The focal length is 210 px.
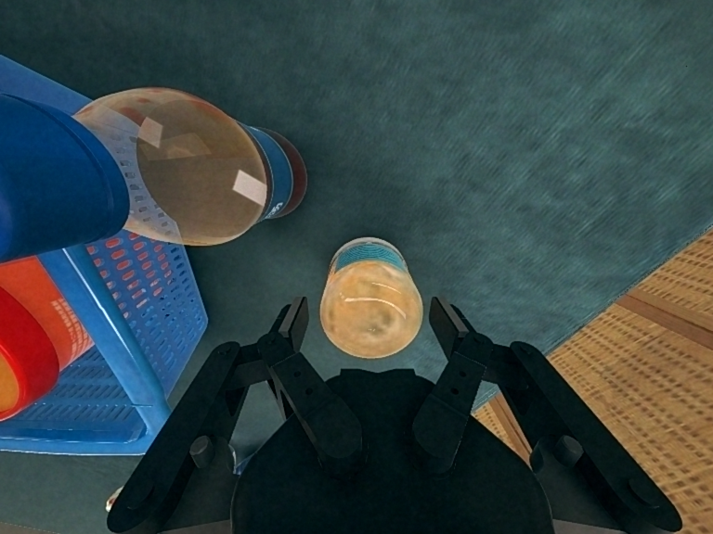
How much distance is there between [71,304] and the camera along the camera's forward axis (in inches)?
4.15

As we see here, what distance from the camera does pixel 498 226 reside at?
194 mm

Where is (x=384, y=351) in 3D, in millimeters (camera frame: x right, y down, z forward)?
(18, 54, 134)

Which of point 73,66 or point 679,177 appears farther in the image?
point 679,177

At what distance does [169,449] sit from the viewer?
2.42 inches

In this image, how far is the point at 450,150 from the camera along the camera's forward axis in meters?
0.170

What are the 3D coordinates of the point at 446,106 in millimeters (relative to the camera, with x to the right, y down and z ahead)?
(67, -121, 159)

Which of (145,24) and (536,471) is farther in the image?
(145,24)

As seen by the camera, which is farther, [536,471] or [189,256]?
[189,256]

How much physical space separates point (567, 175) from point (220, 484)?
281 mm

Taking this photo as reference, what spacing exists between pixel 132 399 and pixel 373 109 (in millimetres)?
256

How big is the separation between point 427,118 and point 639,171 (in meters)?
0.184

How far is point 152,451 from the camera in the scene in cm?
6.1

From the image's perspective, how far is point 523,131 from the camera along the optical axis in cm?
16.4

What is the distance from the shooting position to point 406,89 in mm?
155

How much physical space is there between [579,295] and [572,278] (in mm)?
25

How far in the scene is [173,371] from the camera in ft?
0.563
